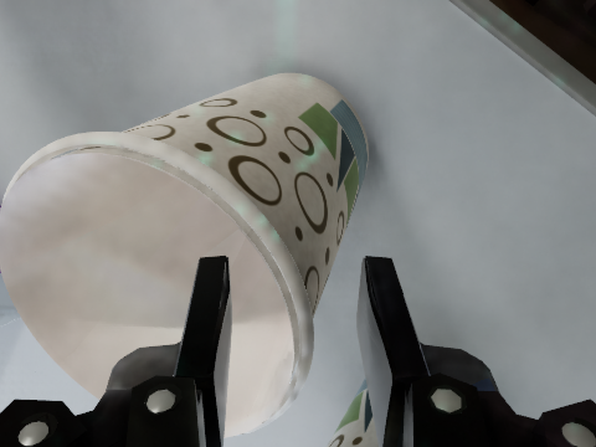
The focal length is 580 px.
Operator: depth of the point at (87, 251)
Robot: 17.9 centimeters
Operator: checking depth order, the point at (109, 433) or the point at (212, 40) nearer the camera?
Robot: the point at (109, 433)
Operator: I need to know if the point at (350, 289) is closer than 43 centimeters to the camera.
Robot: yes
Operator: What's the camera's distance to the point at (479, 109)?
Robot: 20.5 centimeters
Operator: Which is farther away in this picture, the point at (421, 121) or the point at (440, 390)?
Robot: the point at (421, 121)
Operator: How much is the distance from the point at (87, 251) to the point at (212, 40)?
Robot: 9.9 centimeters
